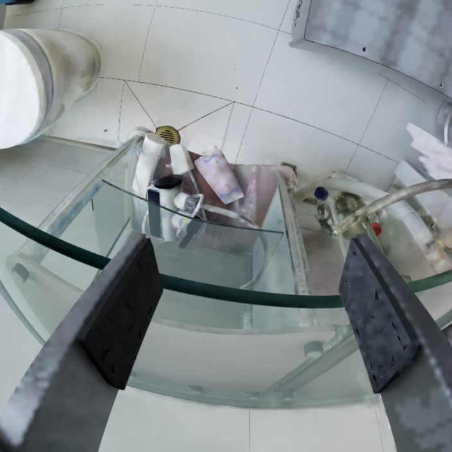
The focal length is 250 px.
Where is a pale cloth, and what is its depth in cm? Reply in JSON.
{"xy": [435, 157], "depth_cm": 51.4}
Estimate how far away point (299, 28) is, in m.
0.486
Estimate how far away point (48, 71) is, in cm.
36.4
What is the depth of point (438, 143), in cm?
47.7
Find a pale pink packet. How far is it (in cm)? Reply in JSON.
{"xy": [213, 163], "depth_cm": 49.8}
